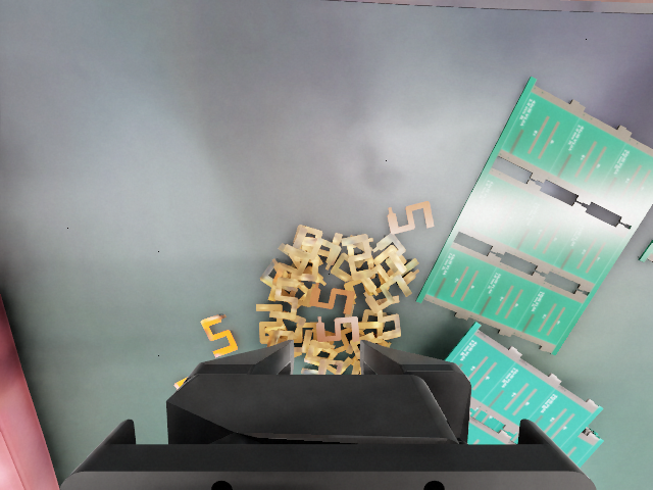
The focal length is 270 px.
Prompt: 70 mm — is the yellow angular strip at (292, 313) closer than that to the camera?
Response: No

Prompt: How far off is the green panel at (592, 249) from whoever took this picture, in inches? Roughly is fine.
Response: Approximately 7 in

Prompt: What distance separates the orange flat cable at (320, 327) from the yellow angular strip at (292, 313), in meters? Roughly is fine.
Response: Approximately 0.02 m

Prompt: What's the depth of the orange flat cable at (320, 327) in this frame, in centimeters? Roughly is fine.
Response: Approximately 18 cm

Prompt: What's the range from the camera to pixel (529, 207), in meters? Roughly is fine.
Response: Approximately 0.17 m

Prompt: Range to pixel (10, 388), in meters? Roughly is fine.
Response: Approximately 0.16 m

